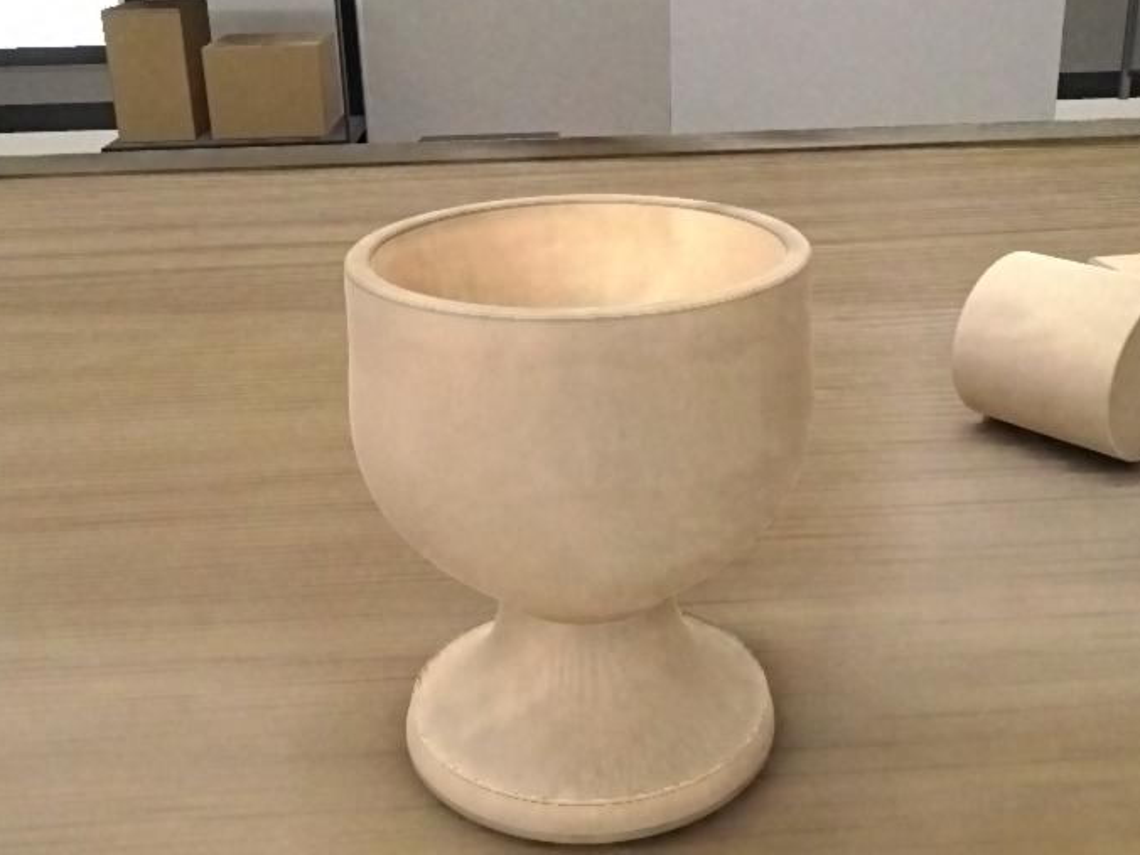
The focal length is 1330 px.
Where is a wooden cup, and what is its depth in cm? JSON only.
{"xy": [584, 415], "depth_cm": 11.5}
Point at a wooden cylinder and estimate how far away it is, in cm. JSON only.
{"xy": [1076, 351], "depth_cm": 20.9}
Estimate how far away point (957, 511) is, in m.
0.20
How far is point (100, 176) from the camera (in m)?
0.46
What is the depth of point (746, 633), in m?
0.17
